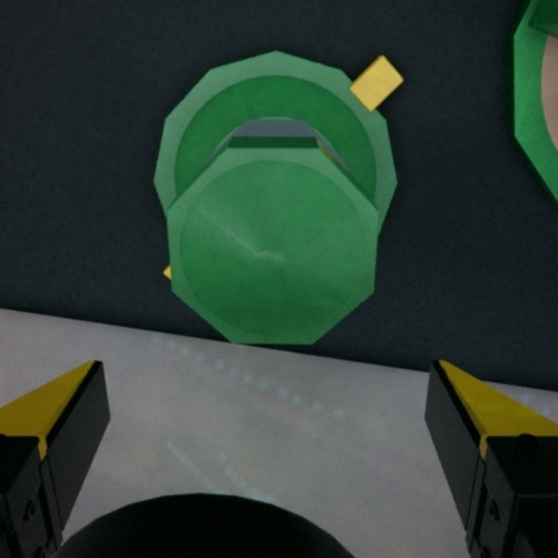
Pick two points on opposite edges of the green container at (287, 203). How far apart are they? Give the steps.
Physical span ≈ 10.6 cm
Opposite edges: (157, 190), (389, 204)
Span in the image = √((389 - 157)² + (204 - 190)²) = 232 px
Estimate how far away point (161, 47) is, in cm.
23.6
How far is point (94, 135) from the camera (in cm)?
25.0
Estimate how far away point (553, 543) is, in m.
0.084
